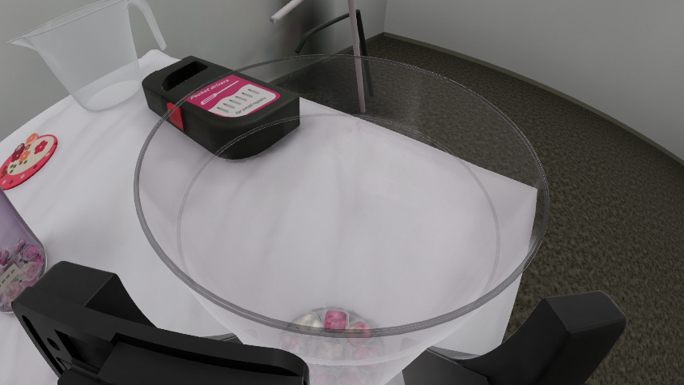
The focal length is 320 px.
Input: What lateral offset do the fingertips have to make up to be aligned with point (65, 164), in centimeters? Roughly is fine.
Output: Approximately 32cm left.
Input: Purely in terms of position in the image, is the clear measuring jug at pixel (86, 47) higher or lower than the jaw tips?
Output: In the image, the clear measuring jug at pixel (86, 47) appears higher than the jaw tips.
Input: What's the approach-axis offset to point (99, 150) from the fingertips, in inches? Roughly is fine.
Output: 7in along the approach axis.
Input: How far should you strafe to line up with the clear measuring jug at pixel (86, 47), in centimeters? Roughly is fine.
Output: I'd say 32cm left.
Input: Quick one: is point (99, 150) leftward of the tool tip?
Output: Yep
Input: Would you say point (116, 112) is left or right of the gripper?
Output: I'd say left.
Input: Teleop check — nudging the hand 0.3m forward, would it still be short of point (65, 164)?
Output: Nope
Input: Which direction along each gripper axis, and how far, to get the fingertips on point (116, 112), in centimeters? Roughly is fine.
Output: Shift 31cm left, 9cm up and 26cm forward.
